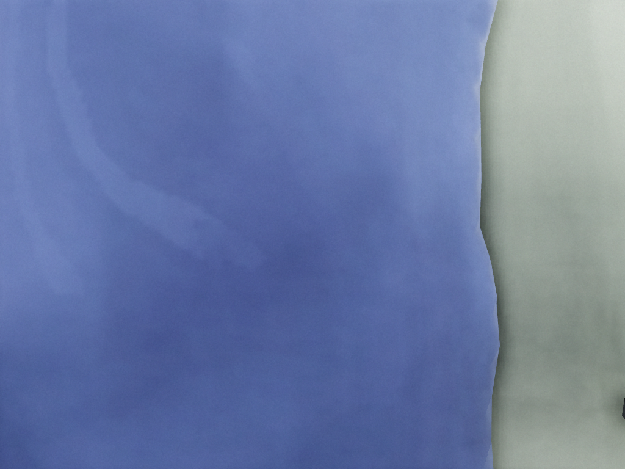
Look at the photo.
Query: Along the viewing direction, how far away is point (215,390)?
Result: ~53 millimeters
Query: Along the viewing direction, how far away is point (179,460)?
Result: ~53 millimeters
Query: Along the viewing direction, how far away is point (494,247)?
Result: ~82 millimeters
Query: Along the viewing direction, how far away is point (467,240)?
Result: ~60 millimeters
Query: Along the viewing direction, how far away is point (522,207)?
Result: ~82 millimeters
